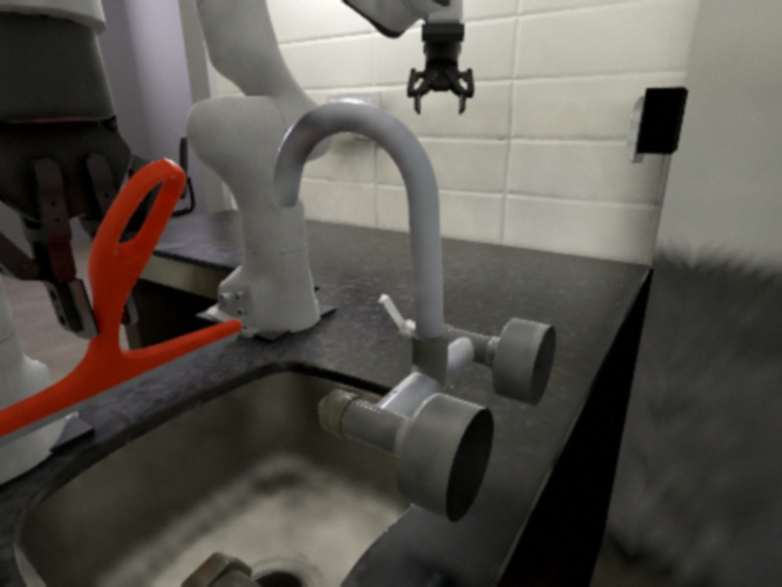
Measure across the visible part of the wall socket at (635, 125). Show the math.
True span ≈ 8.1 cm
Endpoints: (635, 103), (635, 162)
Apparent span = 162 - 103 = 59 px
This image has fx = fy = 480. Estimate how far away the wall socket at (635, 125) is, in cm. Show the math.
Distance from the camera = focal length × true span / apparent span = 480 × 8.1 / 59 = 65.9 cm
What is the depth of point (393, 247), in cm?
142.7
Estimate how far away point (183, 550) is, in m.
0.667
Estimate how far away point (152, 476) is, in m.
0.653
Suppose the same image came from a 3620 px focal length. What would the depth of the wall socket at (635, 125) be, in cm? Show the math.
Distance from the camera = focal length × true span / apparent span = 3620 × 8.1 / 59 = 497.0 cm
